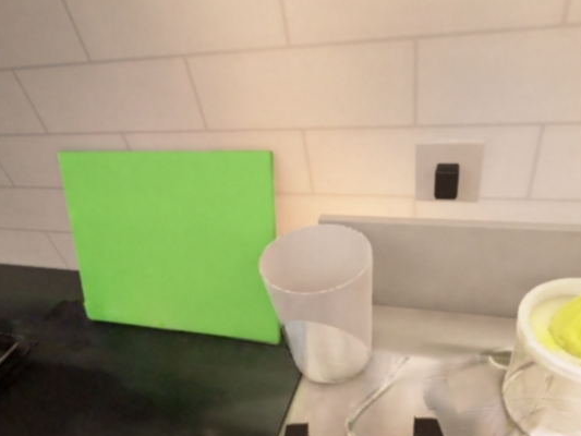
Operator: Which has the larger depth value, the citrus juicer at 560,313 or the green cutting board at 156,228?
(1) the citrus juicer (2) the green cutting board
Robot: 2
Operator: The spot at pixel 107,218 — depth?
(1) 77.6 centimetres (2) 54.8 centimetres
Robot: 1
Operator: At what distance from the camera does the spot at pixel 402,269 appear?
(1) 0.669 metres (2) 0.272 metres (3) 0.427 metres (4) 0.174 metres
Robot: 1
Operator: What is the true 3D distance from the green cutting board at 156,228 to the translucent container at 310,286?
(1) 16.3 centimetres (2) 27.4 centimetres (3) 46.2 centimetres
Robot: 2
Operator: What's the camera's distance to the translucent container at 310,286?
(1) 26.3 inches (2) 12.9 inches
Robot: 1
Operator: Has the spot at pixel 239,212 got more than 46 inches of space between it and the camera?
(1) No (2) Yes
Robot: 1
